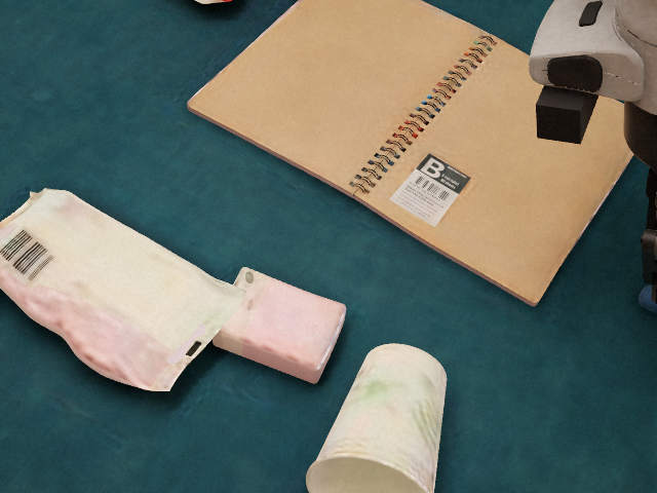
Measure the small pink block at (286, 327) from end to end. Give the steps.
Actual span ≈ 6.6 cm
Edge pixels: (237, 309), (334, 346)
Apparent span = √((334 - 237)² + (346 - 309)²) = 104 px
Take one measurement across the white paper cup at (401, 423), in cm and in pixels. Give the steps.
Actual span ≈ 6.1 cm
Edge pixels: (337, 416), (441, 428)
Apparent span = √((441 - 337)² + (428 - 416)²) = 105 px
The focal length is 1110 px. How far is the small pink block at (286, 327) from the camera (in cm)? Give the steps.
Distance = focal length · actual span / apparent span = 1110 · 6.6 / 104 = 70.4 cm
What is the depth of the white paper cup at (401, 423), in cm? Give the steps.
Distance = focal length · actual span / apparent span = 1110 · 6.1 / 105 = 64.5 cm
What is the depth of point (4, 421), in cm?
67.2
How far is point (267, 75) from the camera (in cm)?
85.9
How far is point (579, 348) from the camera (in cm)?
74.0
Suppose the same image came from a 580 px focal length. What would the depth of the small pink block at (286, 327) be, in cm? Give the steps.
Distance = focal length · actual span / apparent span = 580 · 6.6 / 104 = 36.8 cm
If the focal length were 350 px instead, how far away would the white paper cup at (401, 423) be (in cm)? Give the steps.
Distance = focal length · actual span / apparent span = 350 · 6.1 / 105 = 20.3 cm
